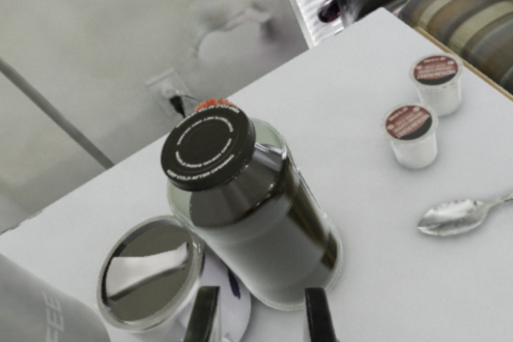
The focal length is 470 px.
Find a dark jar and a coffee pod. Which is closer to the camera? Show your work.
Dark jar: pixel (240, 222), depth ≈ 28.9 cm
Coffee pod: pixel (437, 93), depth ≈ 43.8 cm
Depths: 28.9 < 43.8
Answer: dark jar
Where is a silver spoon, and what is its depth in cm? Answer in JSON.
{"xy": [445, 217], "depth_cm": 39.2}
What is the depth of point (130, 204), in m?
0.547
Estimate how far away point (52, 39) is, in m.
0.874
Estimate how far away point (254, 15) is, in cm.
99.5
